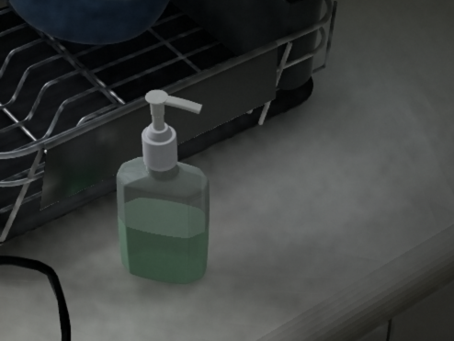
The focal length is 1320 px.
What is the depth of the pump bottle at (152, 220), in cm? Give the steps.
Physical size ~ 7.4 cm
Edges: (118, 220), (209, 220)
Size in the image = 209 - 118 = 91 px
Depth = focal length * physical size / size in the image = 1320 * 7.4 / 91 = 107.3 cm
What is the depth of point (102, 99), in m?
1.239
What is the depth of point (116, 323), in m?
1.052
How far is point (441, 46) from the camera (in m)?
1.371
